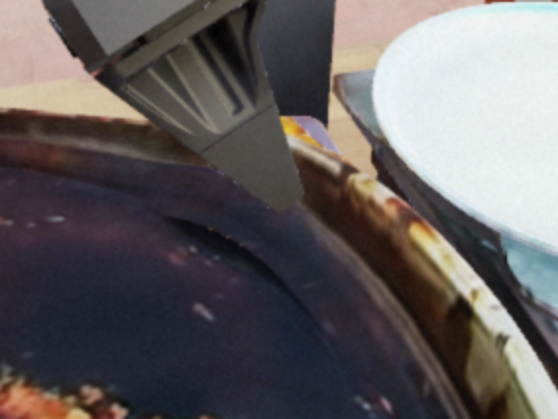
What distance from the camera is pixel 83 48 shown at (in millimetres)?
196

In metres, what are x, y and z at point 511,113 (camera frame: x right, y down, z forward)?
(0.139, -0.058, 0.521)

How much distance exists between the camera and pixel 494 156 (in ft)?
1.596

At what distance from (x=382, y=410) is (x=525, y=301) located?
0.334 ft

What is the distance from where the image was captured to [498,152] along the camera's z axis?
1.606 feet

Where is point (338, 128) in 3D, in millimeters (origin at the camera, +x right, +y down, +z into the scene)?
(123, -166, 1785)

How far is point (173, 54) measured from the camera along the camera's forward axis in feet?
0.823

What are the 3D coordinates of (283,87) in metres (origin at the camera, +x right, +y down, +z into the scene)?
(0.005, -0.118, 0.839)

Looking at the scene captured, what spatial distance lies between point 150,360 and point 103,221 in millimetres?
101

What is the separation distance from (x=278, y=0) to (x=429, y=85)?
283 millimetres

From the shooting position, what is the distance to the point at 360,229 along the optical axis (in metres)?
0.384

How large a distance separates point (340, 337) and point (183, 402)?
0.072 metres

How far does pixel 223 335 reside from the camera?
0.381 metres

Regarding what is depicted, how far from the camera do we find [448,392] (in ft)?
1.104

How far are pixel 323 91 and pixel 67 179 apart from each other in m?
0.439

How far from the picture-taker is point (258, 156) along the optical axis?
0.875ft

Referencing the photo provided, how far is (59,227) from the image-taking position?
17.29 inches

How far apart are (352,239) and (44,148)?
0.626ft
